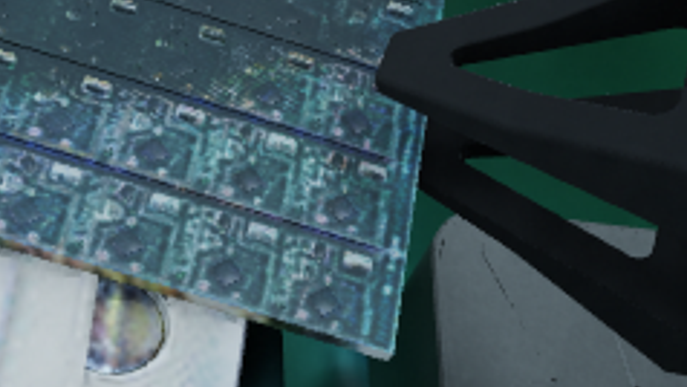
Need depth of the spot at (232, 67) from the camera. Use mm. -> 262 mm.
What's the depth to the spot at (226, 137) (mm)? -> 252 mm.
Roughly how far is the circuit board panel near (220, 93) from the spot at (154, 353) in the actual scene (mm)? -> 61 mm.
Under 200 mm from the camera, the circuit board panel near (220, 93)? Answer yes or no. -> No.
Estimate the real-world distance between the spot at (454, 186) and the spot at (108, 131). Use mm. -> 77 mm.
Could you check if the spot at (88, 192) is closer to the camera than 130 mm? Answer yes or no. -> No.
